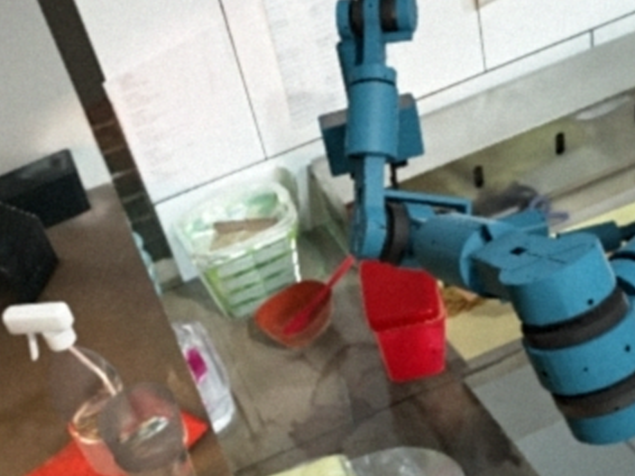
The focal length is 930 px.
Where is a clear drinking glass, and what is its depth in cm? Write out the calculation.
Location: (134, 437)
Opposite edges: (120, 470), (187, 448)
Size in pixels = √((187 - 120)² + (470 - 448)²) = 71 px
Real size ≈ 7.3 cm
Distance from the camera = focal length × real size / size in pixels = 930 × 7.3 / 71 = 95.6 cm
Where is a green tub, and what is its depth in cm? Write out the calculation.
Location: (276, 251)
Opposite edges: (199, 275), (297, 213)
Size in pixels = √((297 - 199)² + (275 - 213)²) = 116 px
Real size ≈ 20.5 cm
Distance from the camera = focal length × real size / size in pixels = 930 × 20.5 / 116 = 164.4 cm
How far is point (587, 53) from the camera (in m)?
1.82
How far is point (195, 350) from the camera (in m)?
1.64
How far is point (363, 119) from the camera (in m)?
1.19
